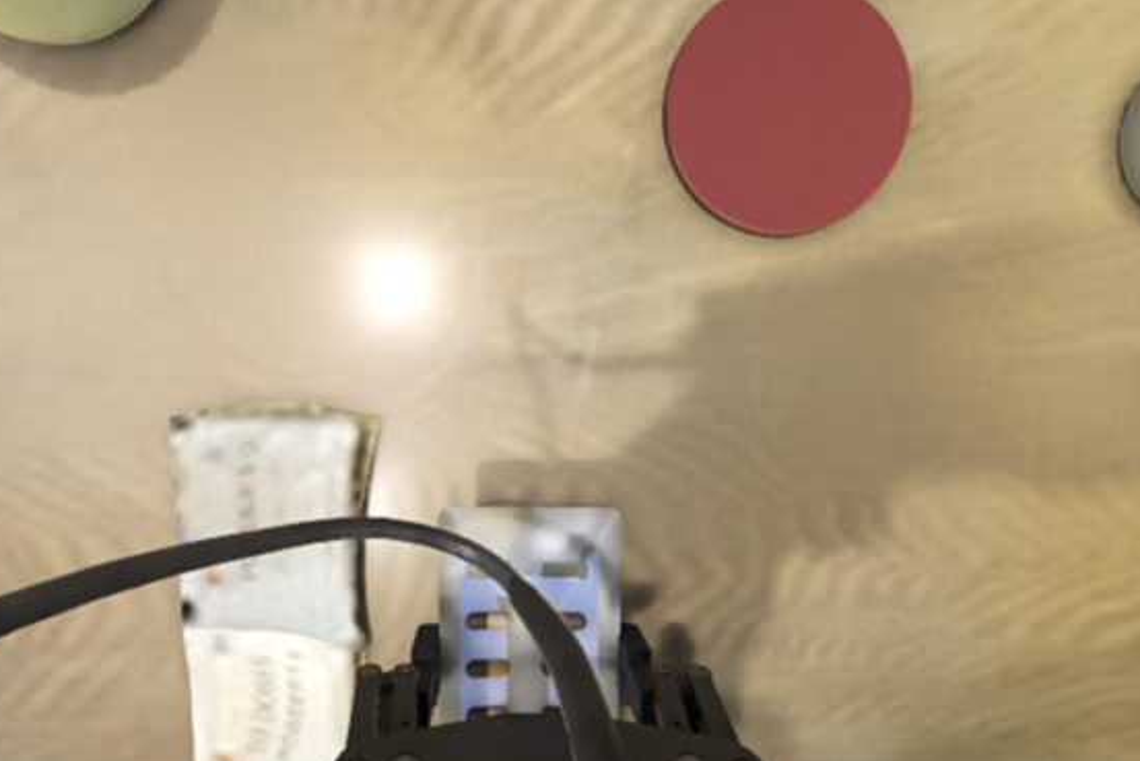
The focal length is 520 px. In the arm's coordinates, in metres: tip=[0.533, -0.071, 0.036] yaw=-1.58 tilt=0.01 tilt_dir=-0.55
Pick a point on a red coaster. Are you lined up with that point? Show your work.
Red coaster: at (802, 52)
Going straight down, the gripper lands at: (522, 609)
Gap right in the picture ≈ 0.098 m
Gap up in the picture ≈ 0.208 m
Picture right, in the arm's axes = (cos(yaw), sin(yaw)) = (cos(-1.58), sin(-1.58)) = (-0.009, -1.000)
Picture up, in the arm's axes = (-sin(yaw), cos(yaw)) = (1.000, -0.009)
Move = gap right * picture right + gap up * picture up = 0.098 * (-0.009, -1.000) + 0.208 * (1.000, -0.009) = (0.207, -0.100) m
Goal = tip + move = (0.533, -0.071) + (0.207, -0.100) = (0.740, -0.171) m
Length of the move = sqrt(0.207^2 + (-0.100)^2) = 0.230 m
Lined up (within 0.02 m)? 0.230 >= 0.02, so no
